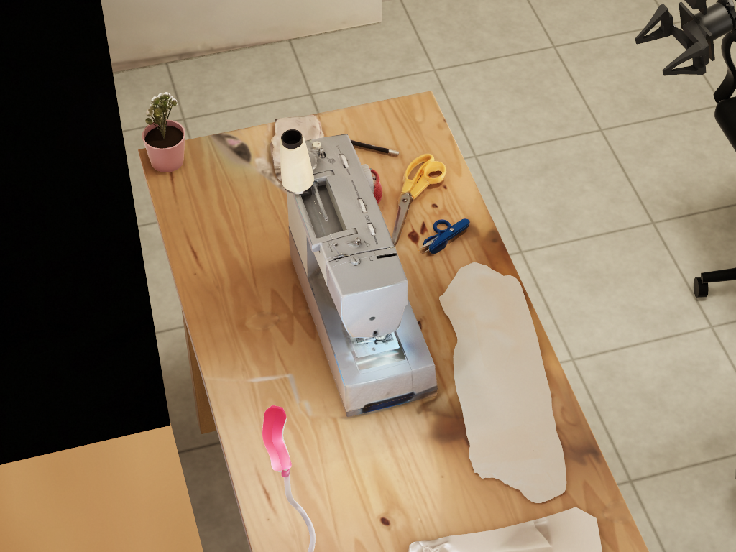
[request] How far does the camera sit from the small potted plant located at (163,144)?
[reply] 10.0 feet
[request] Can you tell me whether the cream thread cone located at (291,146) or the blue thread snips located at (449,233) is closer to the camera?
[reply] The cream thread cone
[request] How far is the yellow handled scissors located at (425,169) beyond the grey sewing machine located at (351,318) as seen from the camera?
[reply] 1.7 feet
[request] Say whether the spot at pixel (484,267) sits closer to the lens than the spot at pixel (522,157) does.
[reply] Yes
[request] Please tell me the depth of the spot at pixel (467,317) as seen from the camera.
[reply] 9.3 feet
[request] In this picture, how far from the camera is the spot at pixel (591,330)?
[reply] 12.5 feet
[request] Determine the distance from the small potted plant located at (163,144) to the cream thread cone located at (291,146).
[reply] 1.8 feet
